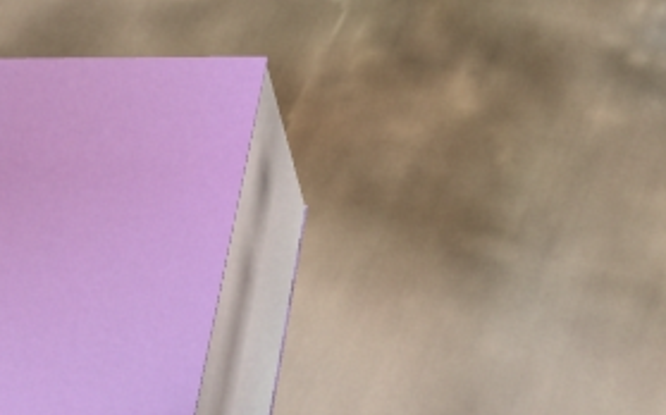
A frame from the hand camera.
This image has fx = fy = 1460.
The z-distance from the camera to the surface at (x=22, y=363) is 17.0 centimetres.
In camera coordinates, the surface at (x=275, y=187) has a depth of 19.7 centimetres.
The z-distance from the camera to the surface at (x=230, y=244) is 17.6 centimetres.
